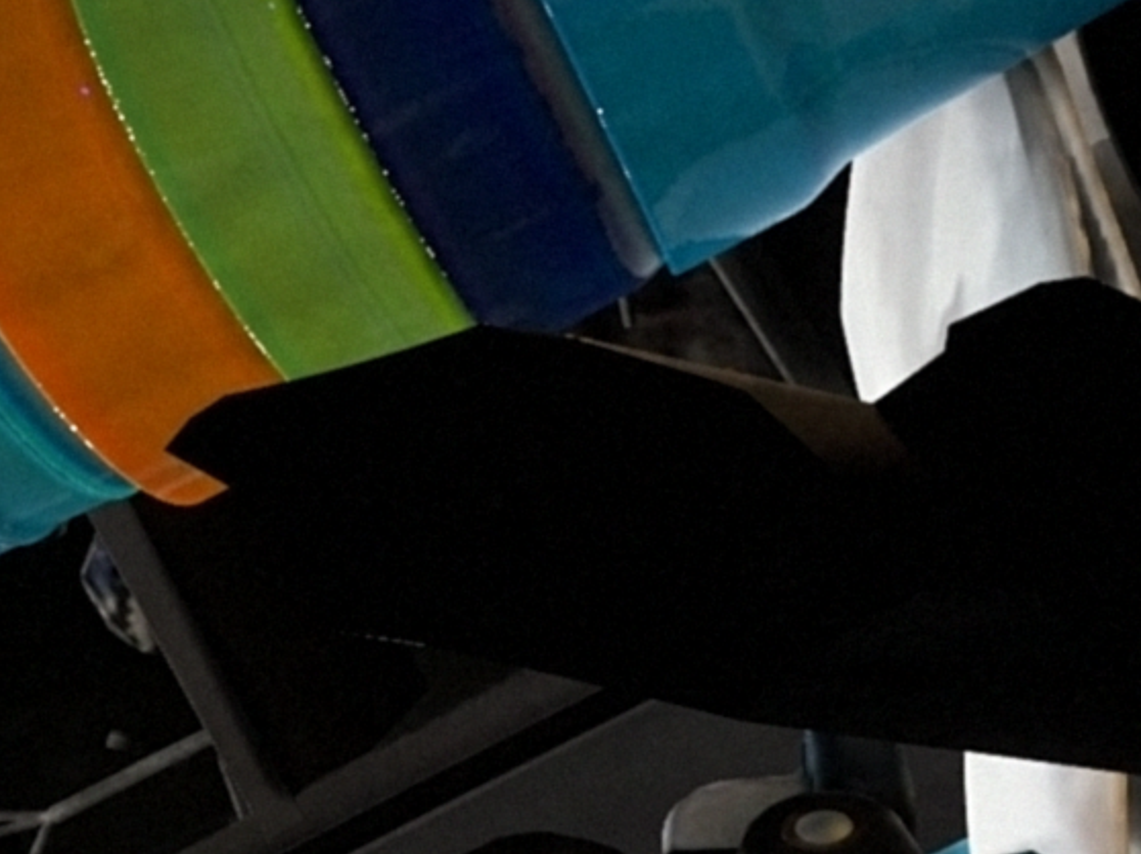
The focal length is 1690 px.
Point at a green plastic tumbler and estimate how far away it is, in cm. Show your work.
Location: (215, 19)
Opposite edges: (151, 175), (335, 83)
Span in pixels = √((335 − 151)² + (175 − 83)²) = 206 px
True span ≈ 2.7 cm
Distance = focal length × true span / span in pixels = 1690 × 2.7 / 206 = 22.2 cm
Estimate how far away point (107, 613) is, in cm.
111.3
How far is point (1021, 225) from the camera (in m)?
0.283
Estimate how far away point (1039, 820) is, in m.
0.266
